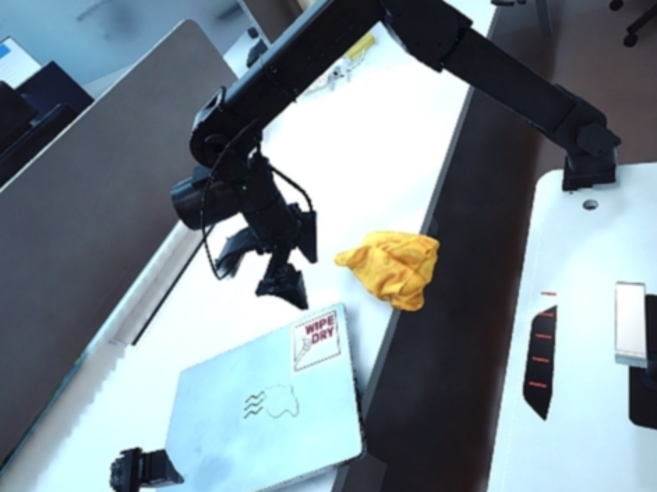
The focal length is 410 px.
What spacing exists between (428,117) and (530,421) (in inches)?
25.27

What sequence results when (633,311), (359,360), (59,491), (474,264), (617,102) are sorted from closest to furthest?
(633,311) → (359,360) → (59,491) → (474,264) → (617,102)

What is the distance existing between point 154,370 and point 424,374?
0.84m

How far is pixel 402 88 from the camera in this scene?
101.5 cm

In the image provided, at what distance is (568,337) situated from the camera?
48.0cm

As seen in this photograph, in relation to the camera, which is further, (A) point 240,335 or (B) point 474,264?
(B) point 474,264

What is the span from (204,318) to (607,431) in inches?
27.04

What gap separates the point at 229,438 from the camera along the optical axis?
61.8 cm

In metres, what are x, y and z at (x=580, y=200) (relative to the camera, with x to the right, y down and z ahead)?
(0.372, -0.068, 0.578)

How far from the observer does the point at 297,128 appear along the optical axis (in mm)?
1163

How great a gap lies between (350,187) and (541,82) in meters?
0.47

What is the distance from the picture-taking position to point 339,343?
0.62m

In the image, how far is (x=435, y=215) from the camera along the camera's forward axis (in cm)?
172.9

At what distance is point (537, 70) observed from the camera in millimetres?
1959

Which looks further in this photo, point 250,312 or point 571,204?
point 250,312

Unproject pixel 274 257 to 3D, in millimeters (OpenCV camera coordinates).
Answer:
(-68, 13, 543)

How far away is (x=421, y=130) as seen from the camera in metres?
0.87
